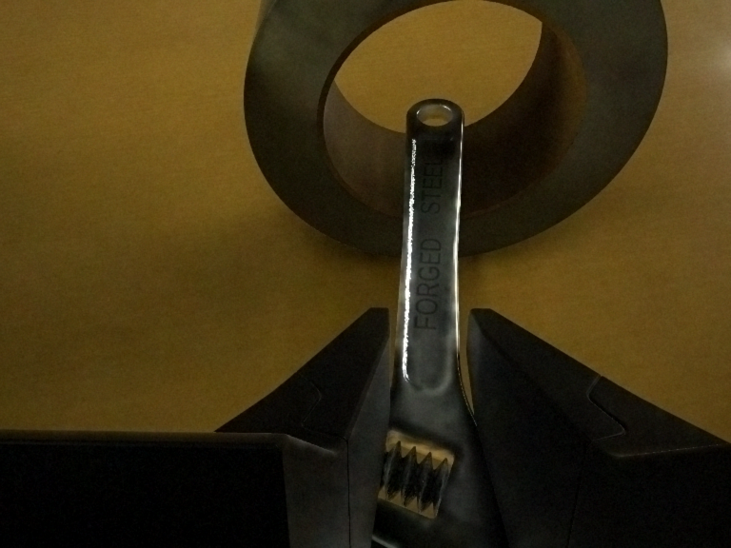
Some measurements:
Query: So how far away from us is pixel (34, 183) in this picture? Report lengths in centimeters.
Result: 24.9 cm.
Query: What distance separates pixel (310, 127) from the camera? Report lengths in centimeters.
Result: 16.7 cm.
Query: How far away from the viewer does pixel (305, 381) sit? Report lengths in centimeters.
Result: 7.2 cm.
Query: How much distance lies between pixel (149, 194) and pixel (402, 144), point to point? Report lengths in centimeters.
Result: 11.3 cm.
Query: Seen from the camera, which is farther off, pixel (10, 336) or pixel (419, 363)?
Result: Pixel (10, 336).
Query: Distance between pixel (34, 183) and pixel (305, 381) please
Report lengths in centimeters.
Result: 23.4 cm.
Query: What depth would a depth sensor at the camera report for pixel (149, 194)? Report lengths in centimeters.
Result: 24.3 cm.
